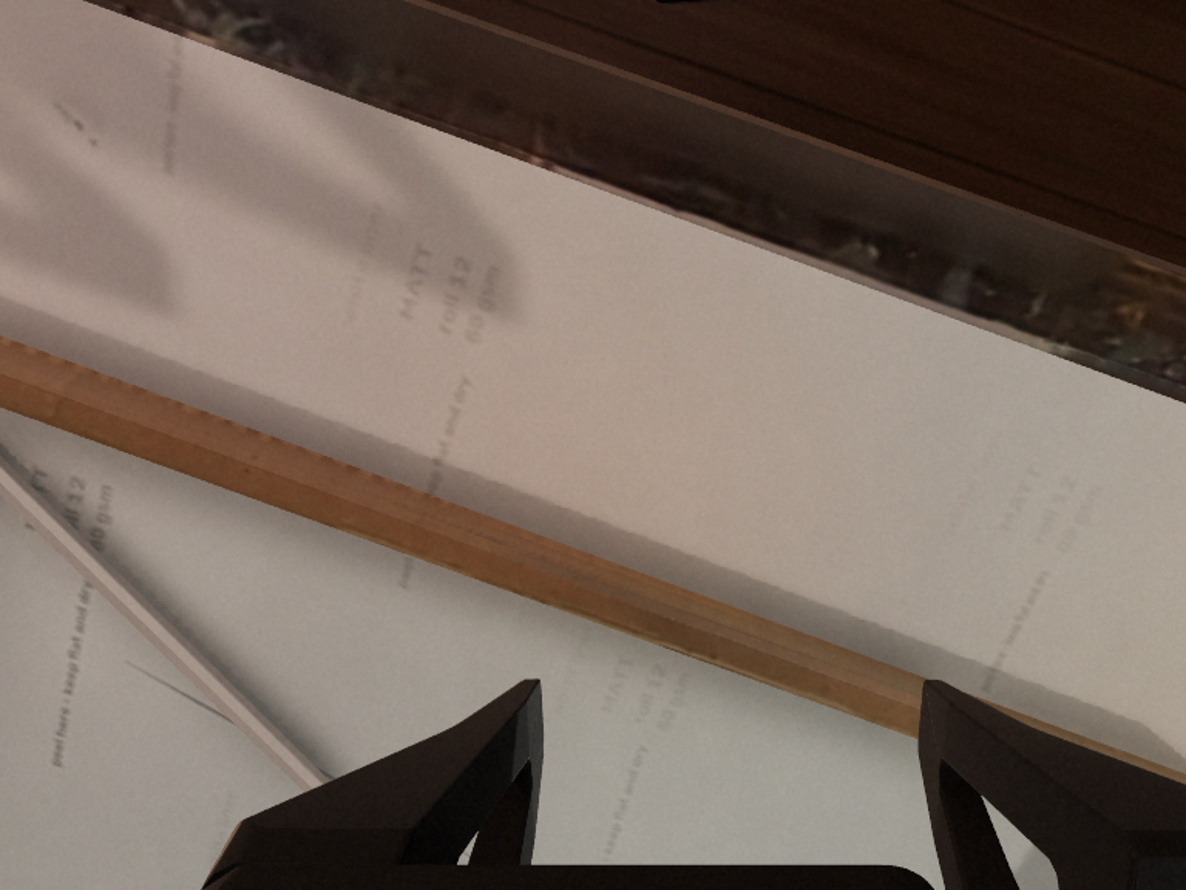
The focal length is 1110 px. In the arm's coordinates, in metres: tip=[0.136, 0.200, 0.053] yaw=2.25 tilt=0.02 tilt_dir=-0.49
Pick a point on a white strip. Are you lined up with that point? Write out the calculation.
White strip: at (289, 754)
Where the gripper would land: (723, 547)
Offset right in the image ~ -0.099 m
Offset up in the image ~ -0.049 m
Image right, in the arm's axes = (cos(yaw), sin(yaw)) = (cos(2.25), sin(2.25)) = (-0.628, 0.778)
Image up, in the arm's axes = (-sin(yaw), cos(yaw)) = (-0.778, -0.628)
Move = offset right * image right + offset up * image up = -0.099 * (-0.628, 0.778) + (-0.049) * (-0.778, -0.628) = (0.100, -0.046) m
New position = tip + move = (0.136, 0.200) + (0.100, -0.046) = (0.236, 0.154) m
Distance to move = sqrt(0.100**2 + (-0.046)**2) = 0.110 m
Lined up (within 0.02 m)? 0.110 >= 0.02, so no
